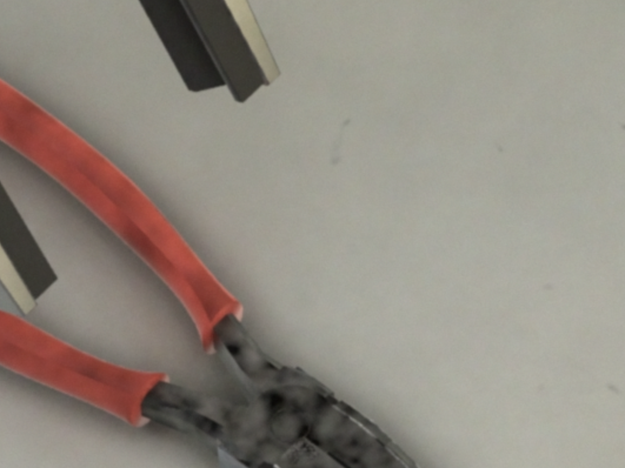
The spot at pixel (343, 453) closer than 20 inches to the lens?
A: Yes
B: No

B: No

From this vantage point, how far off is the red handled pliers near (260, 441)?
A: 65.7 inches
B: 34.3 inches
C: 126.0 inches

B: 34.3 inches

What is the depth value of the spot at pixel (283, 432)?
A: 34.3 inches
B: 75.6 inches

A: 34.3 inches

What's the camera's distance to the spot at pixel (1, 286)?
A: 7.3 inches
B: 3.5 inches
C: 15.2 inches
D: 31.6 inches

D: 31.6 inches

